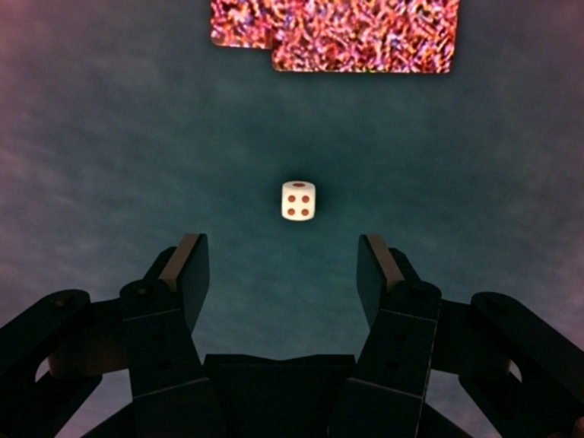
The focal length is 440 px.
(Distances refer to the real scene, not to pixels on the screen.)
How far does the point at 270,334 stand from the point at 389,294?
0.541 feet

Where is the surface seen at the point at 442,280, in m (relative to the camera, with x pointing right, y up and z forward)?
(0.089, -0.036, 0.260)

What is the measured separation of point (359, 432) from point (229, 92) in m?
0.191

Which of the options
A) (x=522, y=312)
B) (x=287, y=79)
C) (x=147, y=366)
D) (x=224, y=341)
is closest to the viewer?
(x=147, y=366)

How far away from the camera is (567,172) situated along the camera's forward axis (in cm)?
23.7

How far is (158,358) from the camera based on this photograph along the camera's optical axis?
0.080 m

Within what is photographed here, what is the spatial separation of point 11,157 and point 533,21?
0.273 meters

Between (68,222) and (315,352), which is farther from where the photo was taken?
(315,352)

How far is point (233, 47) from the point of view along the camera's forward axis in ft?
0.707

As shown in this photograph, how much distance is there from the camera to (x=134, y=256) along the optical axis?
0.256 m

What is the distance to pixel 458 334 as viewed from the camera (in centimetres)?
10.9

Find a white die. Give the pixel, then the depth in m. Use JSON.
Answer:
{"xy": [293, 207], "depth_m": 0.226}

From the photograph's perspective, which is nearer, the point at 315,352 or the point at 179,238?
the point at 179,238

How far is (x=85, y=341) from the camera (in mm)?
107

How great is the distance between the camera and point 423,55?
21.3cm

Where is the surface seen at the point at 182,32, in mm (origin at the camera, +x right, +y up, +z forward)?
(-53, 90, 213)

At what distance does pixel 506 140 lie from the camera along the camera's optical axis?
23.1cm

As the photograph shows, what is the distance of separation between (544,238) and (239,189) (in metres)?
0.174
